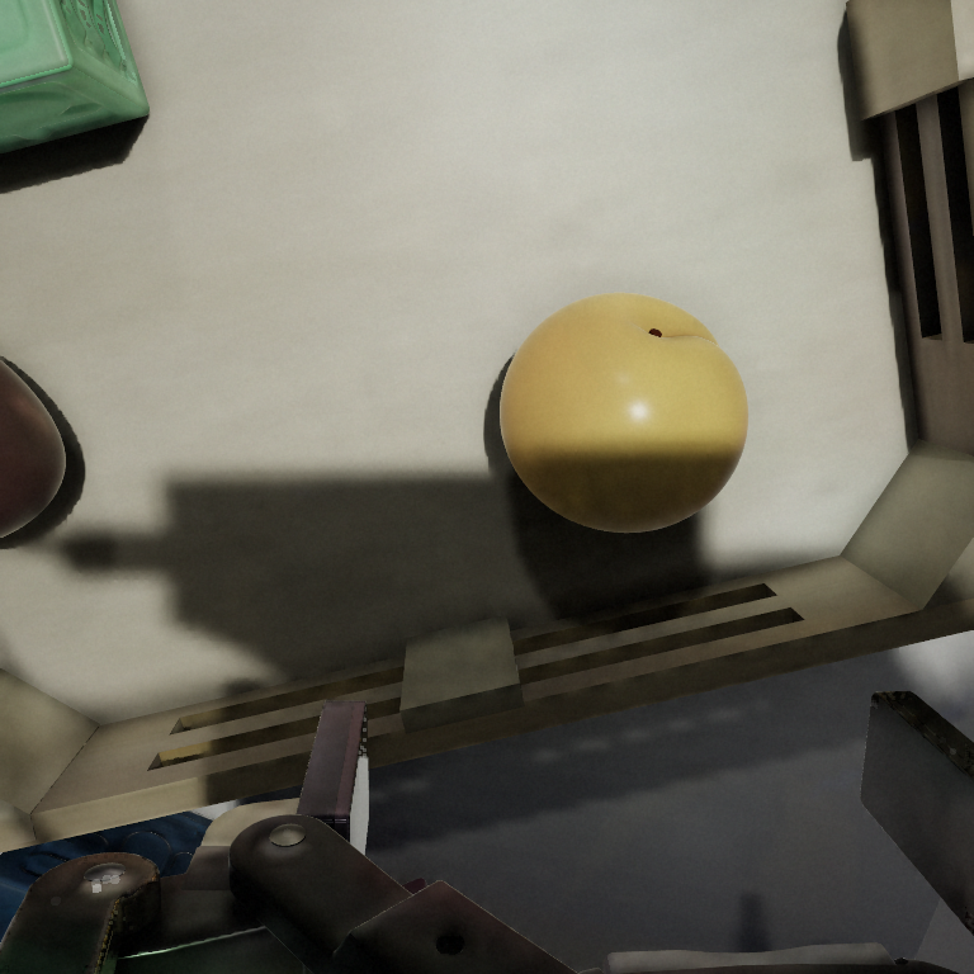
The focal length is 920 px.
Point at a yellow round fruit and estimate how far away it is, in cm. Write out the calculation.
Pixel: (674, 415)
Endpoints: (549, 316), (695, 512)
Size in the image = sqrt((695 - 549)^2 + (512 - 316)^2) = 244 px
Physical size: about 5.7 cm
Distance = focal length * physical size / size in the image = 920 * 5.7 / 244 = 21.5 cm
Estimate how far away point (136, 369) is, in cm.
24.8
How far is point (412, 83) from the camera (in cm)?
23.6
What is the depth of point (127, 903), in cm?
9.5
